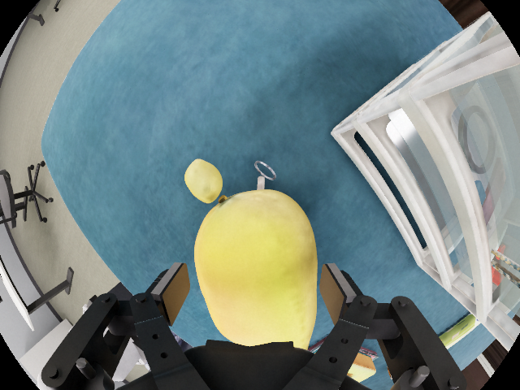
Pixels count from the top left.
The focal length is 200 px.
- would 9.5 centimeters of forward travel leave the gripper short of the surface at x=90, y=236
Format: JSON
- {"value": true}
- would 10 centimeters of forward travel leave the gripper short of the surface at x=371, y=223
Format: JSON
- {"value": false}
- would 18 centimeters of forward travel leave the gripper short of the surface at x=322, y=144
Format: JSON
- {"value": false}
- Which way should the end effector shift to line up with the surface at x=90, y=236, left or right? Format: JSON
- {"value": "left"}
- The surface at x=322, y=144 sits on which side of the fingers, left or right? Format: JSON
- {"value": "right"}
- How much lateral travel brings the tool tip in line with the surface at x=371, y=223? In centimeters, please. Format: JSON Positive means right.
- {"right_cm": 12.6}
